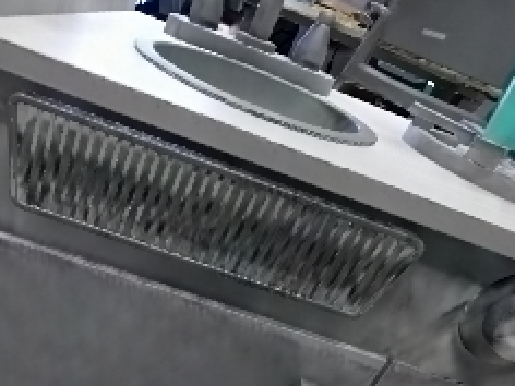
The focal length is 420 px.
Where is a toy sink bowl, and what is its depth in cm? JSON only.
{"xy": [273, 97], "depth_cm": 34.2}
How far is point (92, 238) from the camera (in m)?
0.20
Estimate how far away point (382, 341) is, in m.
0.22
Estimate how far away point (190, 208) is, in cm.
18.8
